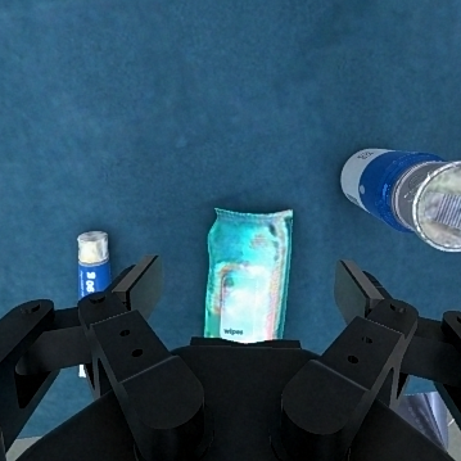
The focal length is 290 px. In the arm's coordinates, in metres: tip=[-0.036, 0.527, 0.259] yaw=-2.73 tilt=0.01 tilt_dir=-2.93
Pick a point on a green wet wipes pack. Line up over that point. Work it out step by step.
Green wet wipes pack: at (266, 248)
Going straight down, the gripper lands at: (250, 196)
Error right in the picture ≈ 0.018 m
Error up in the picture ≈ -0.049 m
Picture right, in the arm's axes = (cos(yaw), sin(yaw)) = (cos(-2.73), sin(-2.73)) = (-0.916, -0.400)
Picture up, in the arm's axes = (-sin(yaw), cos(yaw)) = (0.400, -0.916)
Move = error right × picture right + error up × picture up = 0.018 × (-0.916, -0.400) + (-0.049) × (0.400, -0.916) = (-0.036, 0.038) m
Goal = tip + move = (-0.036, 0.527) + (-0.036, 0.038) = (-0.072, 0.565) m
Distance to move = √((-0.036)² + 0.038²) = 0.052 m
Lined up before the move (within 0.02 m)? 0.052 ≥ 0.02, so no
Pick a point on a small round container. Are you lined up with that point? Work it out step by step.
Small round container: at (406, 193)
Going straight down, the gripper lands at: (250, 196)
Error right in the picture ≈ 0.107 m
Error up in the picture ≈ 0.031 m
Picture right, in the arm's axes = (cos(yaw), sin(yaw)) = (cos(-2.73), sin(-2.73)) = (-0.916, -0.400)
Picture up, in the arm's axes = (-sin(yaw), cos(yaw)) = (0.400, -0.916)
Move = error right × picture right + error up × picture up = 0.107 × (-0.916, -0.400) + 0.031 × (0.400, -0.916) = (-0.086, -0.071) m
Goal = tip + move = (-0.036, 0.527) + (-0.086, -0.071) = (-0.122, 0.456) m
Distance to move = √((-0.086)² + (-0.071)²) = 0.112 m
Lined up (within 0.02 m)? 0.112 ≥ 0.02, so no
